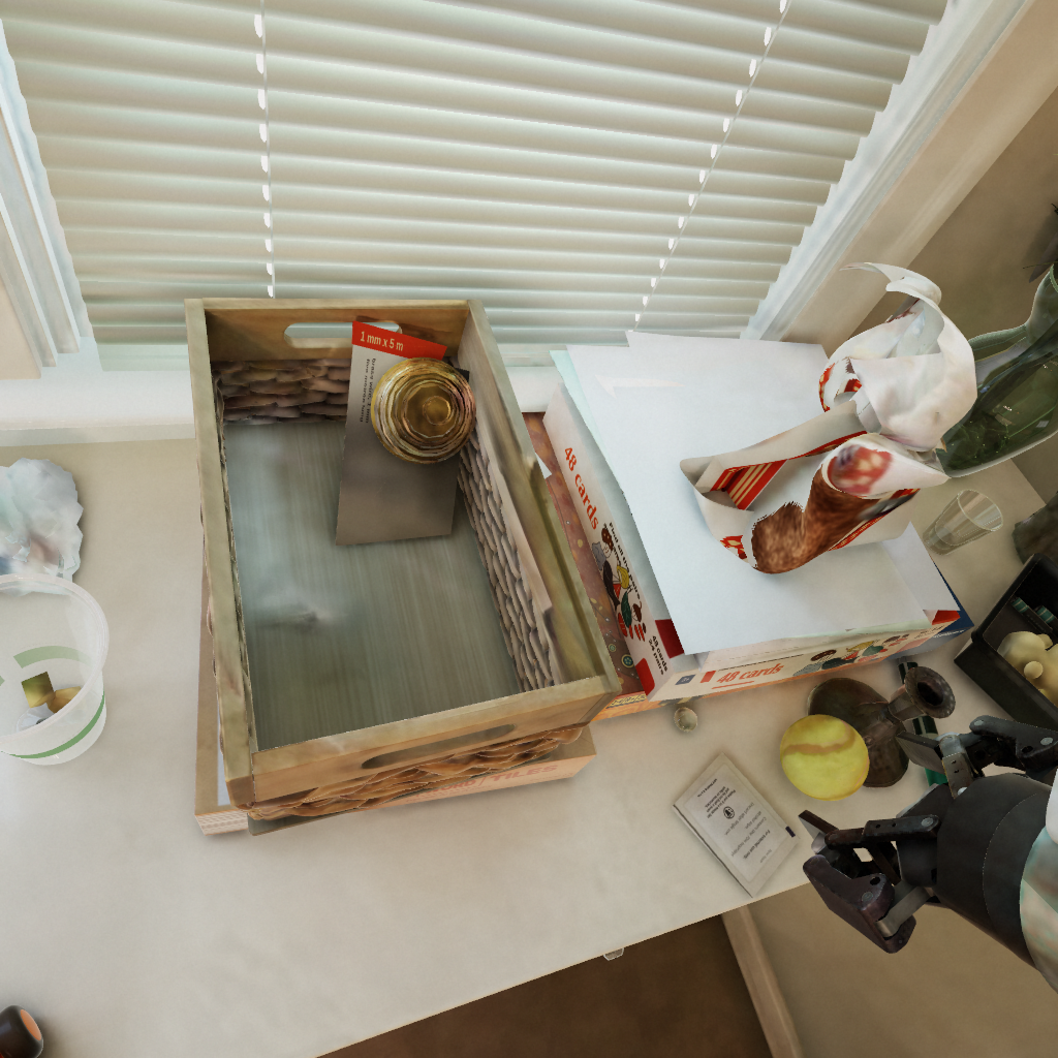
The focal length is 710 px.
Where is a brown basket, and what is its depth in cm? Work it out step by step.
Location: (395, 621)
Opposite edges: (314, 298), (436, 789)
Size in the image = √((436 − 314)² + (789 − 298)²) = 506 px
Real size ≈ 31.8 cm
Distance = focal length × real size ÷ size in the image = 710 × 31.8 ÷ 506 = 44.6 cm
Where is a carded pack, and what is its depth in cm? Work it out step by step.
Location: (418, 414)
Opposite edges: (400, 539), (416, 338)
Size in the image = √((416 − 400)² + (539 − 338)²) = 202 px
Real size ≈ 14.1 cm
Distance = focal length × real size ÷ size in the image = 710 × 14.1 ÷ 202 = 49.6 cm
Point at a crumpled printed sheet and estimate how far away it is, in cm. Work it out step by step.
Location: (876, 429)
Opposite edges: (741, 559), (944, 314)
Size in the image = √((944 − 741)² + (559 − 314)²) = 318 px
Real size ≈ 20.2 cm
Distance = focal length × real size ÷ size in the image = 710 × 20.2 ÷ 318 = 45.1 cm
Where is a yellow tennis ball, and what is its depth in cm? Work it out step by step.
Location: (823, 740)
Opposite edges: (795, 786), (853, 728)
Size in the image = √((853 − 795)² + (786 − 728)²) = 82 px
Real size ≈ 6.2 cm
Distance = focal length × real size ÷ size in the image = 710 × 6.2 ÷ 82 = 53.7 cm
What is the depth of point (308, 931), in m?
0.43
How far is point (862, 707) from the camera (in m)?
0.59
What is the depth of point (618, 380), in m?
0.60
